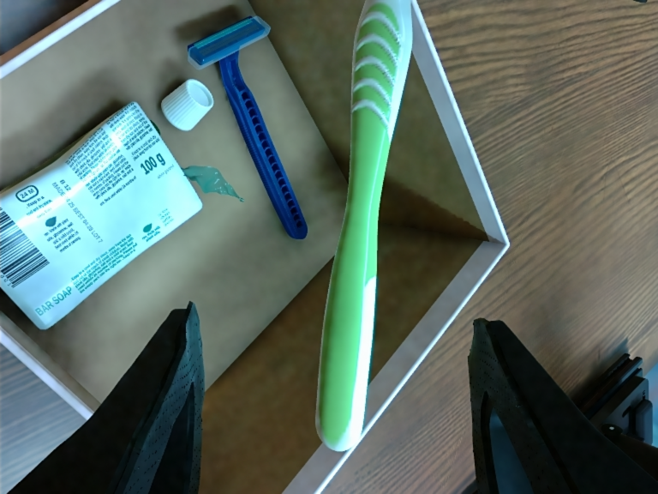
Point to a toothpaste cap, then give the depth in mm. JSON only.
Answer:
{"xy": [183, 105], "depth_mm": 262}

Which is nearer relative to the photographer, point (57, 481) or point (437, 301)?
point (57, 481)

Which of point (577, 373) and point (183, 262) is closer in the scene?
point (183, 262)

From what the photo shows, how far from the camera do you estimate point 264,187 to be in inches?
12.49

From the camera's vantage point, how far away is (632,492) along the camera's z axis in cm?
6.6

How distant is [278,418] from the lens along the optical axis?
27.5cm

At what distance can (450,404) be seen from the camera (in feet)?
1.500

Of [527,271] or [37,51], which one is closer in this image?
[37,51]

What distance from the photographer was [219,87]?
0.292m

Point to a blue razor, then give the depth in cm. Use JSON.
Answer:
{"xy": [226, 45], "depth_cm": 26.8}

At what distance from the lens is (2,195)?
221 millimetres

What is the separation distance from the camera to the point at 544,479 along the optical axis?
72mm

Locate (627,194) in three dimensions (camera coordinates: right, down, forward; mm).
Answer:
(297, -52, 590)

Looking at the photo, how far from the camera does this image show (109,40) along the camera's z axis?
0.256 metres

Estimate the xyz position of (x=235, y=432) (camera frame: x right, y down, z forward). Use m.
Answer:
(-0.044, 0.088, 0.281)

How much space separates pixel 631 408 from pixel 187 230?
1.540 ft

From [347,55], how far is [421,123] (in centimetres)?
4.6

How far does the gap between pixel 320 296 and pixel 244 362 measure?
0.179ft

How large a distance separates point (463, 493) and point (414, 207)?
286 mm
